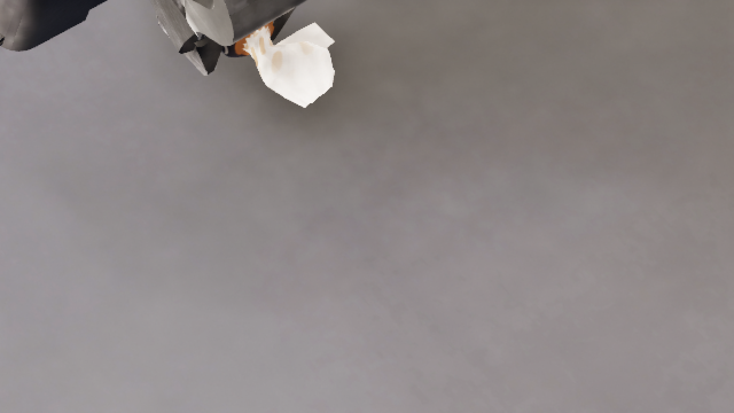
<question>Distance of the spot at column 712, row 270 from the lens in centimetres? Digits only.</question>
<answer>48.3</answer>
<question>Which lies at a shorter distance from the camera: the spot at column 169, row 392 or the spot at column 707, row 16?</question>
<answer>spot at column 169, row 392</answer>
<question>Does the spot at column 295, row 111 sit beyond the 110 cm mark from the camera?</question>
<answer>No.</answer>
<question>What's the 3D distance the spot at column 712, row 270 to the spot at column 295, row 111 in centimetres? Digits only.</question>
<answer>9.3</answer>
<question>Quick sanity check: the spot at column 88, row 263 more than 80 cm out from the camera?</question>
<answer>No.</answer>
<question>Quick one: depth of the spot at column 138, row 233 in centimetres? Digits only.</question>
<answer>47.9</answer>
<question>Give me the range from the camera to the spot at column 561, row 203. I need it in centimetres. Digits only.</question>
<answer>49.2</answer>
